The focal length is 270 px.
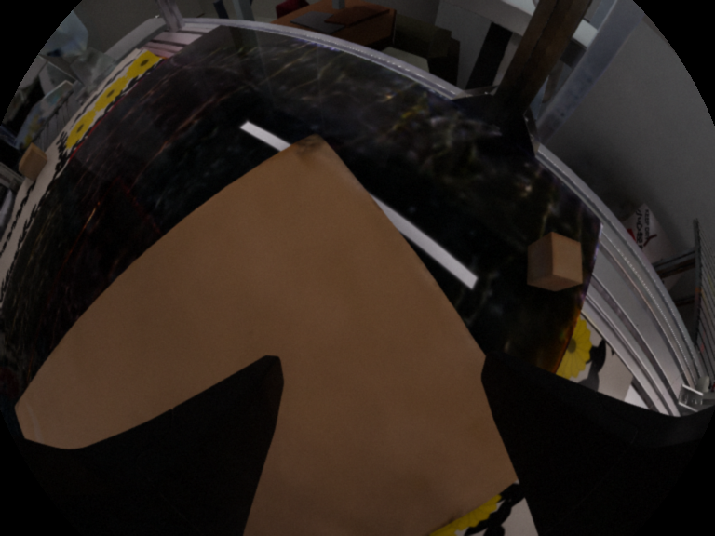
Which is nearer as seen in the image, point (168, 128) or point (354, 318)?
point (354, 318)

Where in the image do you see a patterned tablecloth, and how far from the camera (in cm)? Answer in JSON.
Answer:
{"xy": [139, 69], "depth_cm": 25.1}

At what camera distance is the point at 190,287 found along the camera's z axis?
6.06 inches

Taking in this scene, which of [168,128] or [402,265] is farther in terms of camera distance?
[168,128]

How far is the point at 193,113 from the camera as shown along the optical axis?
0.203 m

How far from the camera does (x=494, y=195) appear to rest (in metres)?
0.181

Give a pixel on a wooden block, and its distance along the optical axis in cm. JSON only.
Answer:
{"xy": [557, 255], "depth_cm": 13.6}

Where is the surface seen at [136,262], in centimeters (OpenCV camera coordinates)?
(-17.4, -0.4, 15.7)

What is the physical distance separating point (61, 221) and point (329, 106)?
35.2 cm

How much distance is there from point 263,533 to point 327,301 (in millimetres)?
178

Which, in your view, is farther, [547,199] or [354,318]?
[547,199]

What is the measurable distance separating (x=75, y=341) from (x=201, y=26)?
1.779ft

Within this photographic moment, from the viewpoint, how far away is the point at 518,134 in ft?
0.618

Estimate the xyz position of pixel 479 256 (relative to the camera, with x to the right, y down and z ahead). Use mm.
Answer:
(84, -8, 168)

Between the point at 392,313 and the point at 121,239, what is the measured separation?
0.238m

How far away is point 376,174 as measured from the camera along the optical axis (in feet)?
0.597

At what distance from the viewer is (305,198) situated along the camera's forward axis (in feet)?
0.542

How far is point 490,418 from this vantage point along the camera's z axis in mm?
130

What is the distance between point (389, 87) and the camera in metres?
0.210
